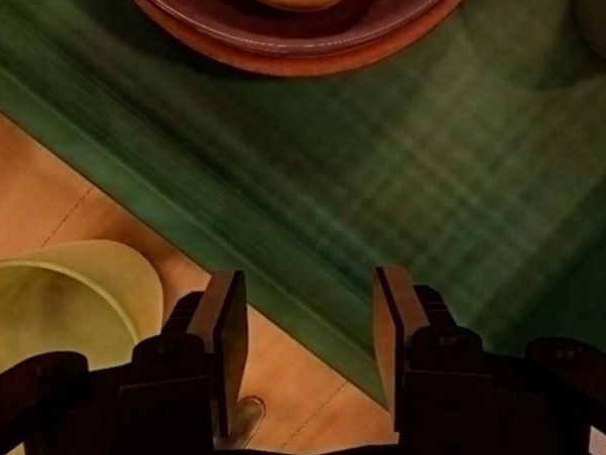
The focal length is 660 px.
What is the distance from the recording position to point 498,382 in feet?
0.358

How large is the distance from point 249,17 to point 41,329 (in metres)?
0.168

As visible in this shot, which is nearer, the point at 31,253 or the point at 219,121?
the point at 31,253

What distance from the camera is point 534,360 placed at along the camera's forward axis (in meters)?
0.105

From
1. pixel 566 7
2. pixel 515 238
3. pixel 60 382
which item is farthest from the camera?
pixel 515 238

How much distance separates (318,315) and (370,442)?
0.123 metres

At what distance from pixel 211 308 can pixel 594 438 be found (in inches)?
10.03

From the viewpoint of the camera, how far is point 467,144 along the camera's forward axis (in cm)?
29.1

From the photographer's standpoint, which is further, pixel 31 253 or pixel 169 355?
pixel 31 253

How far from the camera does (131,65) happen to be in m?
0.288

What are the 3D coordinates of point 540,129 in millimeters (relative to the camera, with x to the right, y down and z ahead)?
(105, -43, 289)

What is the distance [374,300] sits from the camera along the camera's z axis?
6.20 inches

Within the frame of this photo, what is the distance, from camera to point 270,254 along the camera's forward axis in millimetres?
251

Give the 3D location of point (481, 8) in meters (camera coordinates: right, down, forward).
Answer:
(0.076, -0.093, 0.278)

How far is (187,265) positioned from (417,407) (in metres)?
0.237

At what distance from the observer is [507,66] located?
0.283 meters

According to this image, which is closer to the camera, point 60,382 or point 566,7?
point 60,382

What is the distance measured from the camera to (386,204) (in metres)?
0.298

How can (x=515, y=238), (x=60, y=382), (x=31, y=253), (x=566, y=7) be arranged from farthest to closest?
(x=515, y=238) > (x=566, y=7) > (x=31, y=253) > (x=60, y=382)

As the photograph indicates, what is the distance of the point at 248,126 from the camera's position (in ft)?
0.960

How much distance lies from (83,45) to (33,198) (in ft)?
0.240

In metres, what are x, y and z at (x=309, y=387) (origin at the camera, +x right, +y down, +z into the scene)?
(0.003, 0.078, 0.323)

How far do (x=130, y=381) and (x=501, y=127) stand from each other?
0.228 meters
